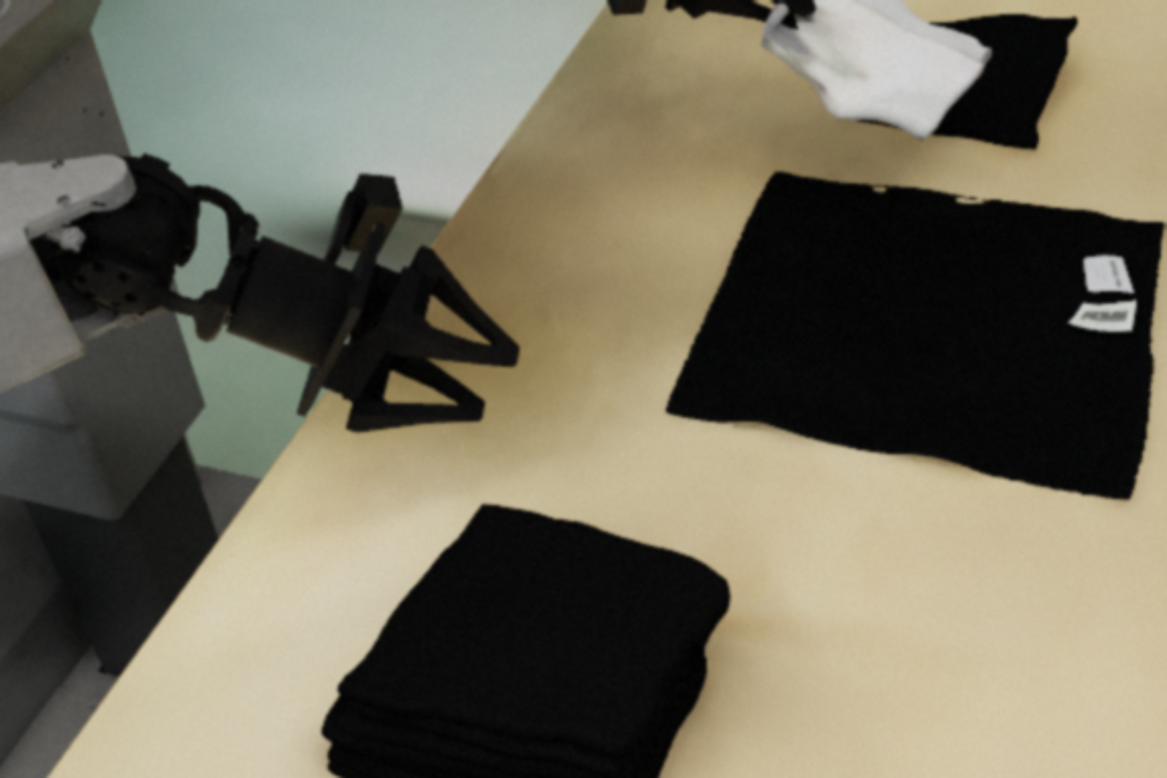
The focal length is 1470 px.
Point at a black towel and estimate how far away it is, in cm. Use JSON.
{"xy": [819, 296], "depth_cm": 111.3}
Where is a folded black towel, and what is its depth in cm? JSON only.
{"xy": [522, 589], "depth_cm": 82.3}
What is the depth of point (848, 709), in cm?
85.0
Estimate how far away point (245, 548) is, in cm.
98.8
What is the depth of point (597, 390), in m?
1.067
